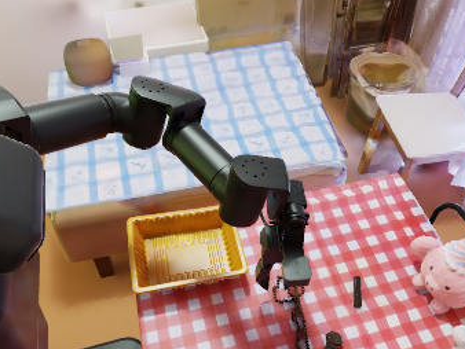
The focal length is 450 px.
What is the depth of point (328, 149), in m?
1.703
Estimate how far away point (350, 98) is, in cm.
247.7
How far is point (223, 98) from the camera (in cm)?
189.2
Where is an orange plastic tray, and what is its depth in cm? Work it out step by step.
Location: (186, 252)
Opposite edges: (129, 256), (240, 241)
Apparent size = √((240 - 129)² + (256 - 241)²) = 112 px
Physical size ≈ 25.5 cm
Depth = focal length × physical size / apparent size = 450 × 25.5 / 112 = 102.5 cm
